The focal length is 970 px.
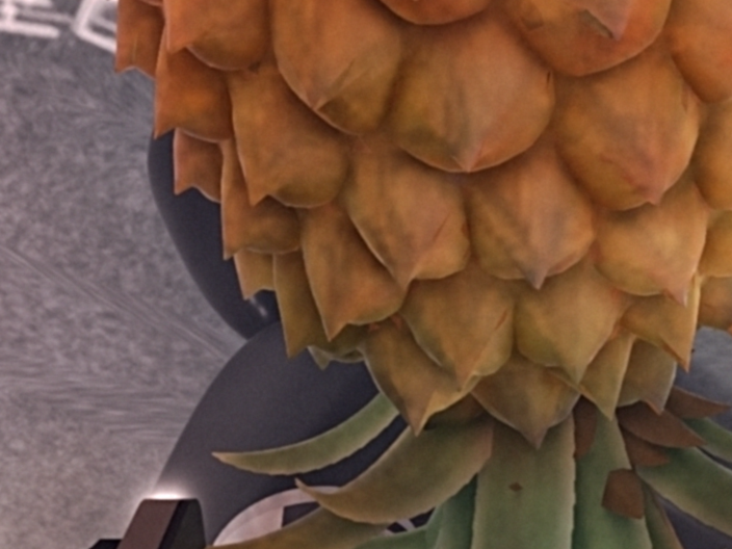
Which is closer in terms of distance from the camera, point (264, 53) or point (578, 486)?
point (264, 53)

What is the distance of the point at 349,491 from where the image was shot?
12.8 centimetres

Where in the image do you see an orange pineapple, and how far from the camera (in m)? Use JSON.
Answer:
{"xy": [432, 59], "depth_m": 0.089}

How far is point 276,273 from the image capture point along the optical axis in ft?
0.401

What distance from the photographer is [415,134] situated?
9.2 centimetres

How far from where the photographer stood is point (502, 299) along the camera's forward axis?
10.6 centimetres

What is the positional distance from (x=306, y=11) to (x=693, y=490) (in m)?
0.088

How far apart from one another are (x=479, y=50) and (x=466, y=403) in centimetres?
5.7

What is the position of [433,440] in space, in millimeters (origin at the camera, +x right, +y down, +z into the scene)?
(9, 23, 134)

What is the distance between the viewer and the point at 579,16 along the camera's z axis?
0.083 metres

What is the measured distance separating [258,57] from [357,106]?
0.043 ft

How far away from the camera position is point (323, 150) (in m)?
0.099

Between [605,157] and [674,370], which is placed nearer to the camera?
[605,157]

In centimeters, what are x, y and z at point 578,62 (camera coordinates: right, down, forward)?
(1.9, -1.9, 8.6)

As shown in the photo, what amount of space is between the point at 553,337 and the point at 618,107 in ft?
0.092

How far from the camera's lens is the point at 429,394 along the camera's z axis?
118 mm

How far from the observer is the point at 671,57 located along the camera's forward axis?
0.299ft
